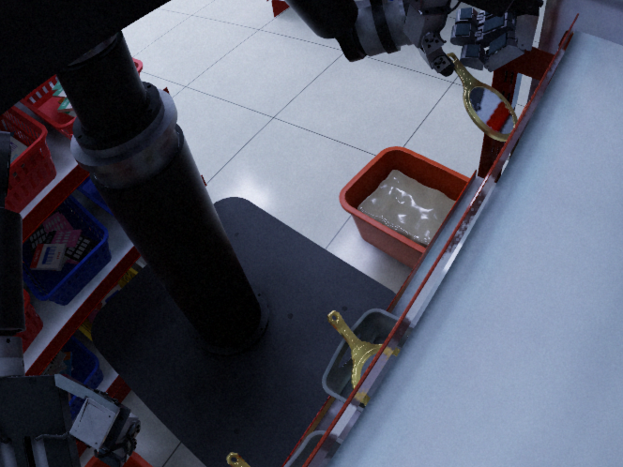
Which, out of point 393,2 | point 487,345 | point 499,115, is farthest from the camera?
point 393,2

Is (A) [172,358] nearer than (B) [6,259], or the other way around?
(B) [6,259]

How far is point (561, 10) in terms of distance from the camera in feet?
1.852

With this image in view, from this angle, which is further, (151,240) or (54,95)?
(54,95)

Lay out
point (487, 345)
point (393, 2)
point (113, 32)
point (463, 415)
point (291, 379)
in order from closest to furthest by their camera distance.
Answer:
1. point (463, 415)
2. point (487, 345)
3. point (113, 32)
4. point (393, 2)
5. point (291, 379)

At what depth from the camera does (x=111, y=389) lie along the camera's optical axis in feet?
4.344

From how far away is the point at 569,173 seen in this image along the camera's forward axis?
0.374 m

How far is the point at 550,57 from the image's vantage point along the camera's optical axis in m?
0.583

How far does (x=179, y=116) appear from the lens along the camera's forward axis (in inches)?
88.81

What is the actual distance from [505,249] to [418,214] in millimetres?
1199

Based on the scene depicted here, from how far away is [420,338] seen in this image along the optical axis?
0.311 meters

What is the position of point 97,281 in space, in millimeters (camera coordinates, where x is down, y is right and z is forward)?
(127, -556, 1176)

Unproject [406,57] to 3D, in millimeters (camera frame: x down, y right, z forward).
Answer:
(-888, 468, 2308)

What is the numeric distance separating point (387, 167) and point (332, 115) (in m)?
0.540

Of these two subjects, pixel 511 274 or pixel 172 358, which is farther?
pixel 172 358

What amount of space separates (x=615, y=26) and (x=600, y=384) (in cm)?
51.6

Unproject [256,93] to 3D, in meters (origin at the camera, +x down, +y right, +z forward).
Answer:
(-0.672, -0.274, 2.278)

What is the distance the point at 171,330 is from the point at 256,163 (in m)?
1.014

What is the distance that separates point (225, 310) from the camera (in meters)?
0.944

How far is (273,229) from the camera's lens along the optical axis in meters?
1.253

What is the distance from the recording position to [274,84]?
2300 millimetres

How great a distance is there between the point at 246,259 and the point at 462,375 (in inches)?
37.55

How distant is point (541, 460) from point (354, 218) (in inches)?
52.82
